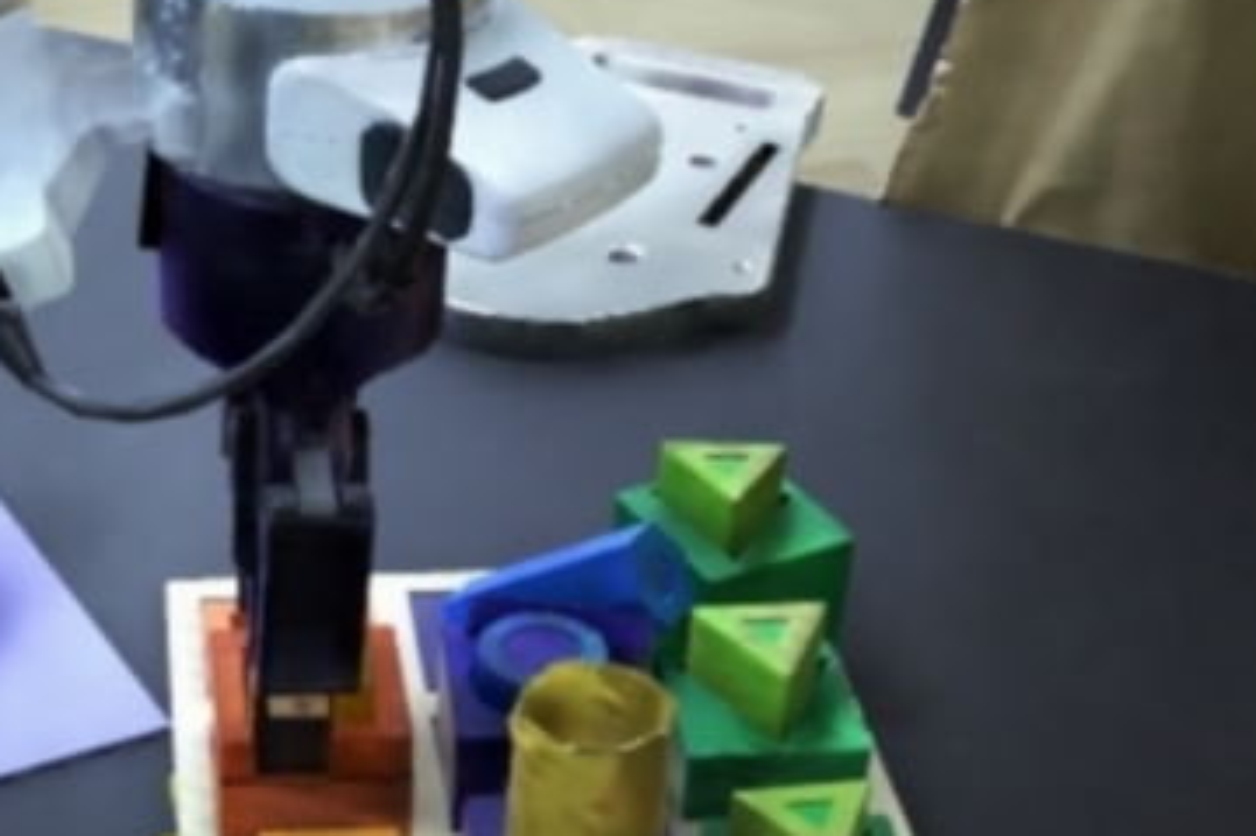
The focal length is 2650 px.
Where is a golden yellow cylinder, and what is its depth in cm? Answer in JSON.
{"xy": [582, 823], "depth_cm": 68.8}
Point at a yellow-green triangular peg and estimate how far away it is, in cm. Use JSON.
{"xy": [750, 498], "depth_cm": 81.2}
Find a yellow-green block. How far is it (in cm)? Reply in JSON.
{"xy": [802, 820], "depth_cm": 72.6}
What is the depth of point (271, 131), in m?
0.614
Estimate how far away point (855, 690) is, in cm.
85.7
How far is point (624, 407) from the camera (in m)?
1.001
